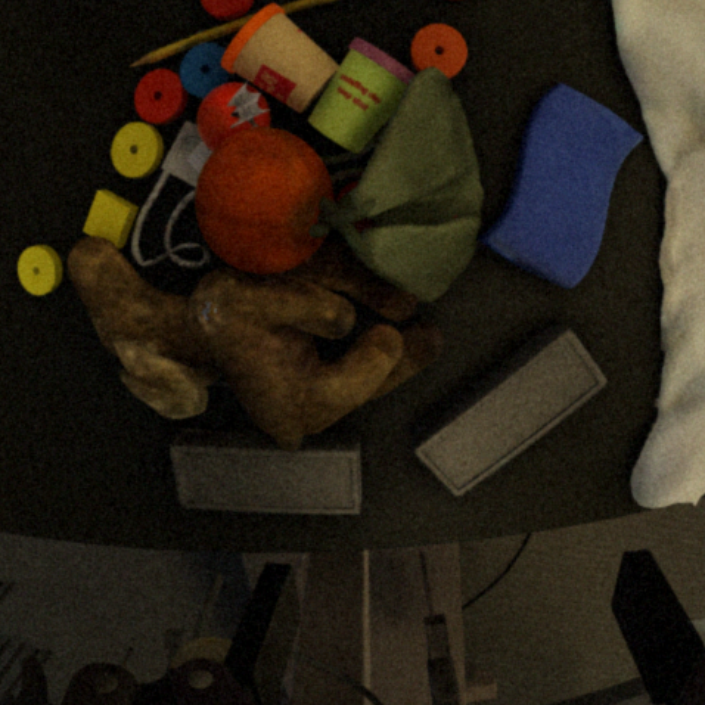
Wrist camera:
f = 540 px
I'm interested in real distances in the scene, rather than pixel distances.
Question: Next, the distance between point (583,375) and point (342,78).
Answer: 23.1 cm

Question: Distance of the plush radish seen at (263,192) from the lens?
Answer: 24.8 cm

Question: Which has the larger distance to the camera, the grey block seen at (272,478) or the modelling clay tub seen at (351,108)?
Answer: the grey block

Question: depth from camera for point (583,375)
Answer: 32.0 cm

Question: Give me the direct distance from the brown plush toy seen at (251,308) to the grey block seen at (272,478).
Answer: 12.1 cm

